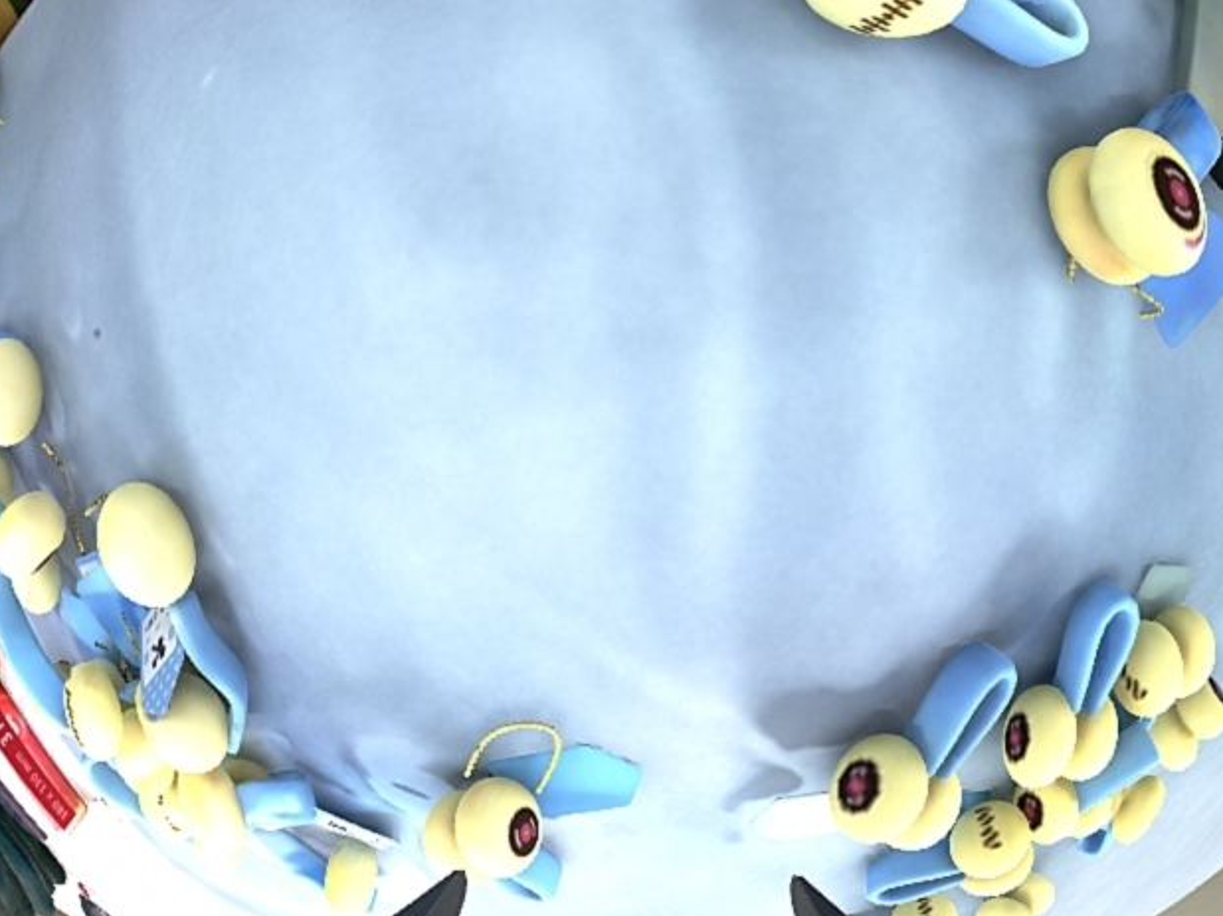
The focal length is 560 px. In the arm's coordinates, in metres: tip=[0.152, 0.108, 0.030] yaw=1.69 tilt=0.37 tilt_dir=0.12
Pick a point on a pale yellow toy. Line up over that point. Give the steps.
Pale yellow toy: pixel (517, 800)
Where the gripper would land: (634, 643)
Error right in the picture ~ -0.044 m
Error up in the picture ~ -0.066 m
Picture right, in the arm's axes = (cos(yaw), sin(yaw)) = (cos(1.69), sin(1.69)) = (-0.119, 0.993)
Picture up, in the arm's axes = (-sin(yaw), cos(yaw)) = (-0.993, -0.119)
Move = error right * picture right + error up * picture up = -0.044 * (-0.119, 0.993) + (-0.066) * (-0.993, -0.119) = (0.071, -0.036) m
Goal = tip + move = (0.152, 0.108) + (0.071, -0.036) = (0.223, 0.072) m
Length of the move = sqrt(0.071**2 + (-0.036)**2) = 0.080 m
Already lined up (within 0.02 m)? 0.080 >= 0.02, so no
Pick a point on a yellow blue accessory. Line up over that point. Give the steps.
Yellow blue accessory: pixel (26, 402)
Where the gripper would land: (634, 643)
Error right in the picture ~ -0.250 m
Error up in the picture ~ 0.098 m
Picture right, in the arm's axes = (cos(yaw), sin(yaw)) = (cos(1.69), sin(1.69)) = (-0.119, 0.993)
Picture up, in the arm's axes = (-sin(yaw), cos(yaw)) = (-0.993, -0.119)
Move = error right * picture right + error up * picture up = -0.250 * (-0.119, 0.993) + 0.098 * (-0.993, -0.119) = (-0.068, -0.260) m
Goal = tip + move = (0.152, 0.108) + (-0.068, -0.260) = (0.084, -0.152) m
Length of the move = sqrt((-0.068)**2 + (-0.260)**2) = 0.269 m
Already lined up (within 0.02 m)? 0.269 >= 0.02, so no
